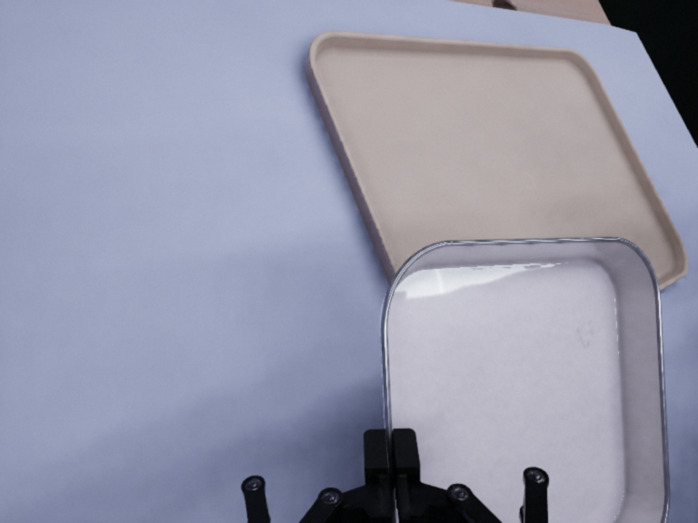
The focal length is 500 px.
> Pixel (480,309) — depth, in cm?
The camera is 20.9 centimetres from pixel (480,309).
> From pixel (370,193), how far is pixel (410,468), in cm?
The distance is about 20.1 centimetres.
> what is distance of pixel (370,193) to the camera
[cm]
It's roughly 32.5 centimetres from the lens.
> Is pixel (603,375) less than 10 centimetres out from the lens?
no
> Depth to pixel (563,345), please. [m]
Its depth is about 0.229 metres.
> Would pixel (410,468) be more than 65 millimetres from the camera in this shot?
yes
